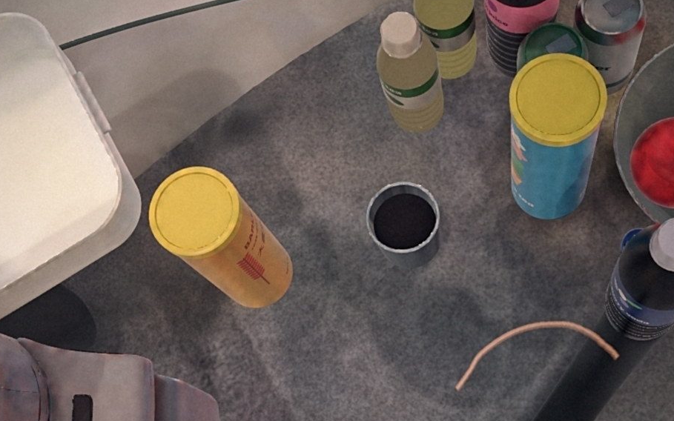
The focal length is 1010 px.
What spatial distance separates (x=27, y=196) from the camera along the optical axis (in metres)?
0.981

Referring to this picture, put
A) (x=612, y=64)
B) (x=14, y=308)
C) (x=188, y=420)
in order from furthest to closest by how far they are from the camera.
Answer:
1. (x=14, y=308)
2. (x=612, y=64)
3. (x=188, y=420)

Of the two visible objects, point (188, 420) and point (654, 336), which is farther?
point (654, 336)

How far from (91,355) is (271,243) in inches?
13.15

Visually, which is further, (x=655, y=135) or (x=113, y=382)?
(x=655, y=135)

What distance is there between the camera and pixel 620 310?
0.778m

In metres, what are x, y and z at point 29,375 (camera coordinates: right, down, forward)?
(-0.149, 0.080, 0.487)

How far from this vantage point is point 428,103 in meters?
0.872

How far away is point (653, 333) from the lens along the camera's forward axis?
804 millimetres

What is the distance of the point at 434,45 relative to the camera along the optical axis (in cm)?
87.7

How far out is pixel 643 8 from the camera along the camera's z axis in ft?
2.672

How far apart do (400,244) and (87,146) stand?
33.9 cm

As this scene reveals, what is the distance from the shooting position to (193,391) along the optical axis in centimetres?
55.5

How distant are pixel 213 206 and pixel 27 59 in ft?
1.299

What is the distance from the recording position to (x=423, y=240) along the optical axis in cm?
85.3

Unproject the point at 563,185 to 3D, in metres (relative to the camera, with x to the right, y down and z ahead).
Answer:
(0.181, -0.020, 0.801)

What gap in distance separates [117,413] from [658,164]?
19.82 inches
